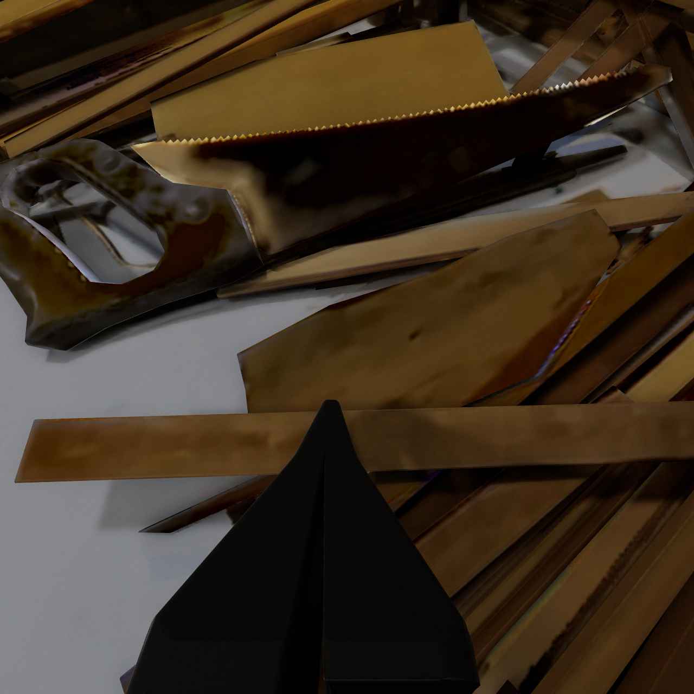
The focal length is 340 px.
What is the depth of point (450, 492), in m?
0.15
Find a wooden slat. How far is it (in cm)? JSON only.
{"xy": [212, 49], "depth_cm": 22.6}
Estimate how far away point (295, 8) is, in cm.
23.2
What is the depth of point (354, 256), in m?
0.20
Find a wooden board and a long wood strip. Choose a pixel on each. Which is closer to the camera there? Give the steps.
Wooden board: pixel (524, 304), depth: about 16.1 cm
Long wood strip: pixel (599, 436), depth: about 13.5 cm
Compare the depths: 13.5 < 16.1
Closer: long wood strip
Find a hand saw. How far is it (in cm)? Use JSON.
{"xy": [313, 180], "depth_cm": 20.2}
